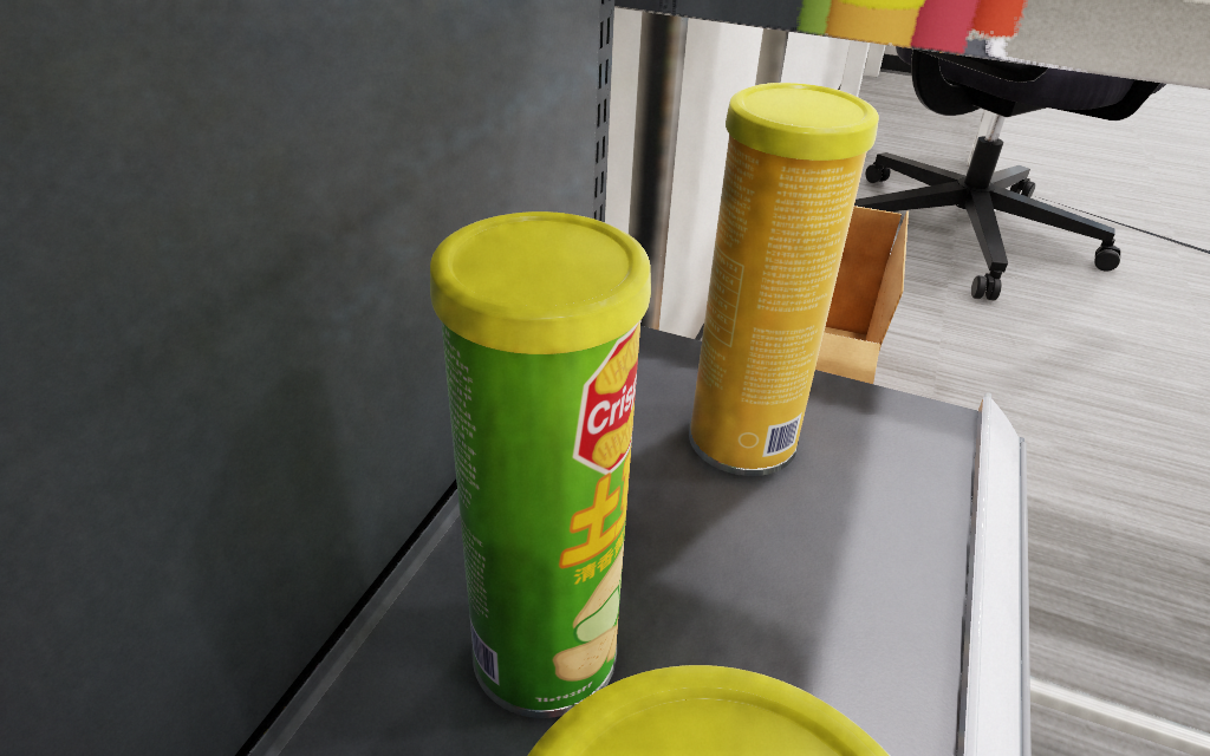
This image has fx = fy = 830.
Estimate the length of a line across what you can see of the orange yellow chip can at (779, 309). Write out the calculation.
Physical span: about 6.4 cm
Opposite edges: (707, 300), (827, 316)
Apparent span = sqrt((827 - 707)^2 + (316 - 300)^2) = 121 px
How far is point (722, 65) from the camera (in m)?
1.17
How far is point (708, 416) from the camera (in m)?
0.49
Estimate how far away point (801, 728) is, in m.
0.14
